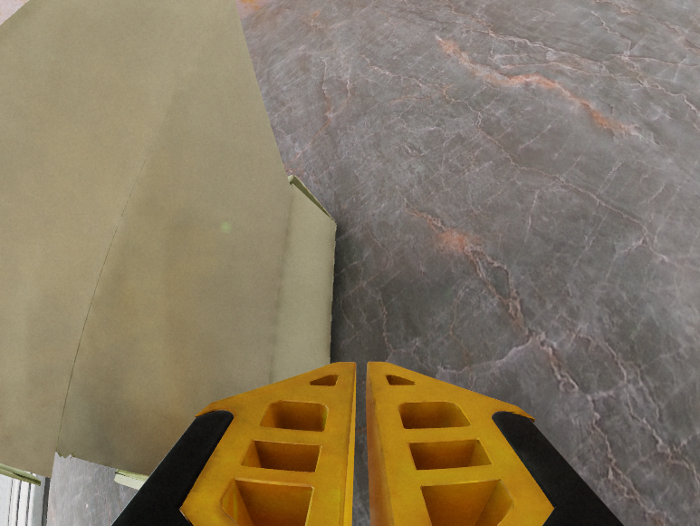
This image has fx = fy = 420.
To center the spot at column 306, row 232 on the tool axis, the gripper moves 0.027 m to the left and 0.018 m down.
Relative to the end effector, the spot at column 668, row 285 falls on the right.
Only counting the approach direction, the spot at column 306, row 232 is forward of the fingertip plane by 0.115 m.
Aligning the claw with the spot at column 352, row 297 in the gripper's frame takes 0.005 m to the left and 0.047 m down.
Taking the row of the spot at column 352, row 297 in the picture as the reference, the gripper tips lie below it.
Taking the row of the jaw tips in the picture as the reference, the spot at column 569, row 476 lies below it.
